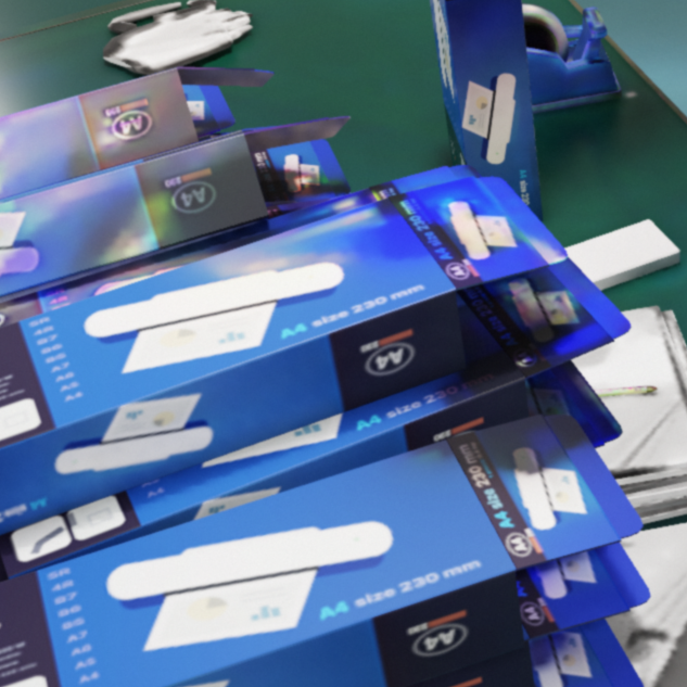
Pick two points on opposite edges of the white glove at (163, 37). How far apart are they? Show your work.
True size ≈ 19.8 cm
Endpoints: (103, 52), (252, 15)
Size in pixels = √((252 - 103)² + (52 - 15)²) = 154 px
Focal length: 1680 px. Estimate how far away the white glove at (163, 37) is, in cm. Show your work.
Distance = focal length · true size / size in pixels = 1680 · 19.8 / 154 = 216.0 cm
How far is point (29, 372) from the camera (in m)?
1.096
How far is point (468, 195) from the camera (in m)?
1.186
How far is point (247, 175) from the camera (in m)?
1.300
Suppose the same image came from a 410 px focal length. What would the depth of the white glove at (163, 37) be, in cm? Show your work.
Distance = focal length · true size / size in pixels = 410 · 19.8 / 154 = 52.7 cm
